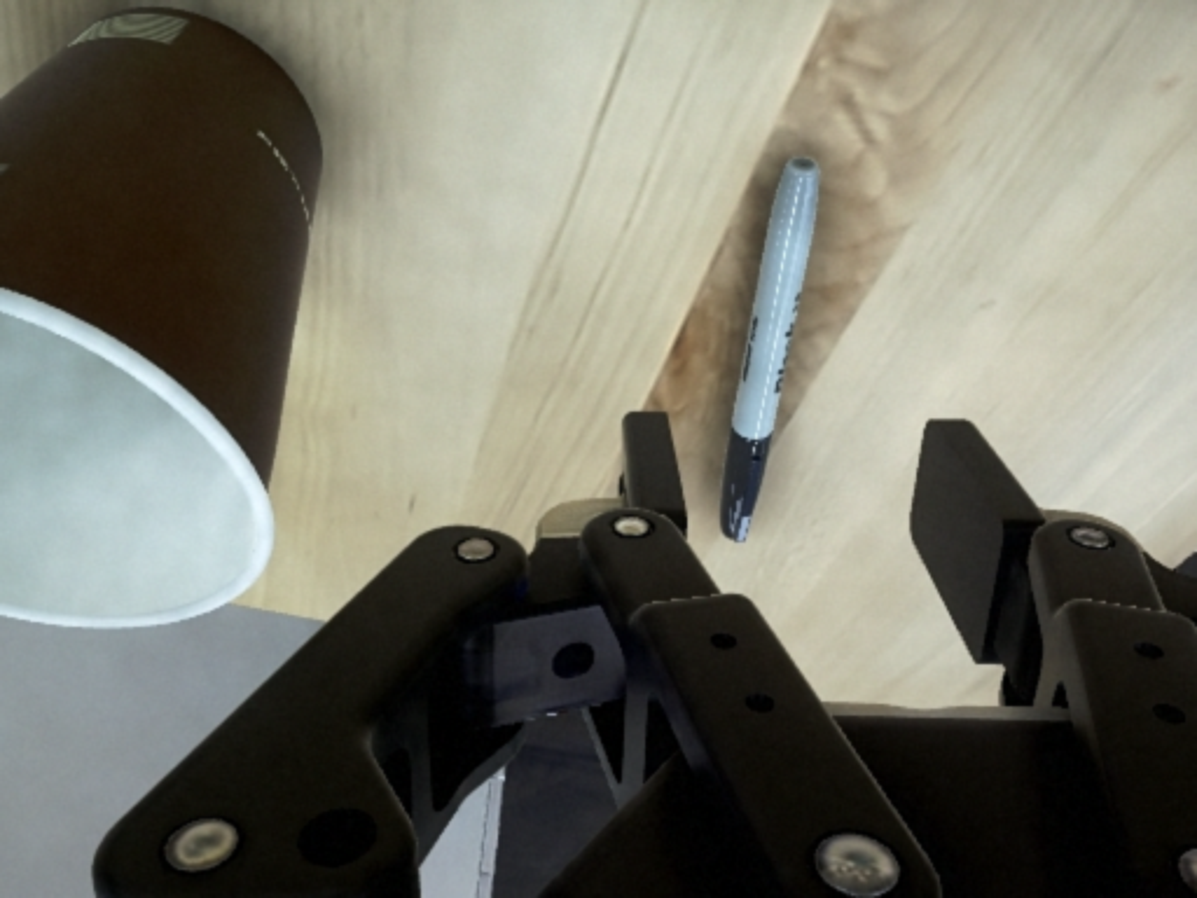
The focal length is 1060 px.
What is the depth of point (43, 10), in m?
0.227
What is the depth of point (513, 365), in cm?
29.9
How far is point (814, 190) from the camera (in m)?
0.243
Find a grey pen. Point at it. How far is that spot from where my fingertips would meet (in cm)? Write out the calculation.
Where the fingertips would meet: pixel (788, 465), depth ≈ 17.3 cm
Grey pen: pixel (796, 195), depth ≈ 24.2 cm
Forward = object depth - fingertip depth = 24.2 - 17.3 = 6.9 cm
Right of the fingertips ≈ 1.4 cm
Down from the fingertips ≈ -6.1 cm
Straight-line distance = √(forward² + right² + down²) = √(6.9² + 1.4² + (-6.1)²) = 9.3 cm
